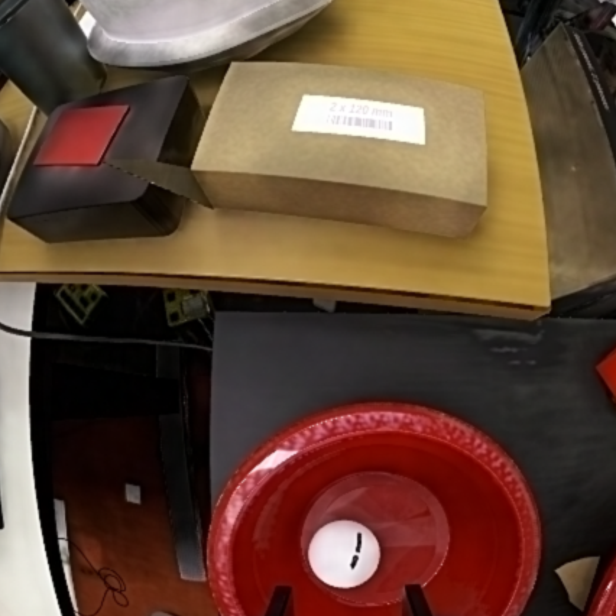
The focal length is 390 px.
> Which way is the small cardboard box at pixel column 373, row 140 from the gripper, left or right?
right
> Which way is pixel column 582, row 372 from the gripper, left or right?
right
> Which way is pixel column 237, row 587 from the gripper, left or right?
left
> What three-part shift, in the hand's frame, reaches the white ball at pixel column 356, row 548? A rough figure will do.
right by 0cm, then up by 1cm, then forward by 4cm
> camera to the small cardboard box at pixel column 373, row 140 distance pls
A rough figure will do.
18cm
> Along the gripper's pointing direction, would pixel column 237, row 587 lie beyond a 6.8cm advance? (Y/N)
N
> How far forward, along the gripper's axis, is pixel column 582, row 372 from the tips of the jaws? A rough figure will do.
8cm
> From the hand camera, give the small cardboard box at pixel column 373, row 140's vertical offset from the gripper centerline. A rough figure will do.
up by 22cm
